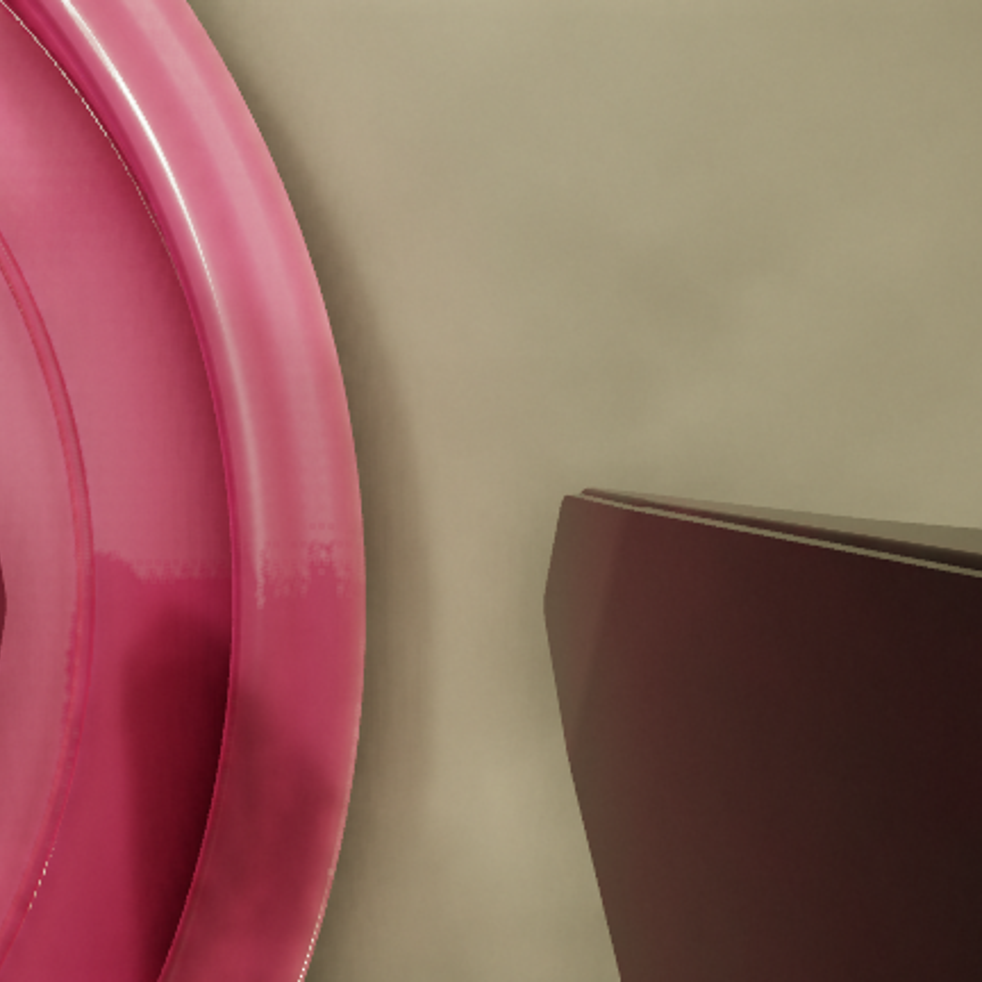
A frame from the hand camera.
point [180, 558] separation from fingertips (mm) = 26
